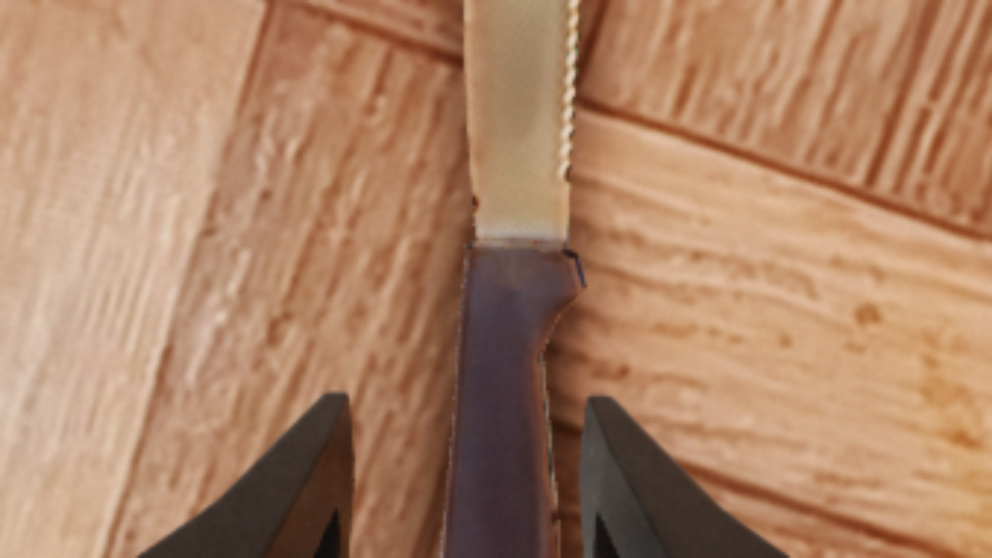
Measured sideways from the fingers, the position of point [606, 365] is 2 cm right.
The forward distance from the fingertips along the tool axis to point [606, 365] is 3 cm.
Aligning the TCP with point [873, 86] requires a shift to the right.
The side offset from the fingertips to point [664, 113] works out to 3 cm right.
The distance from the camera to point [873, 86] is 15 cm.
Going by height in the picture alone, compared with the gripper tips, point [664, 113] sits higher.
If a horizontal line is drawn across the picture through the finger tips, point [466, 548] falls below it.
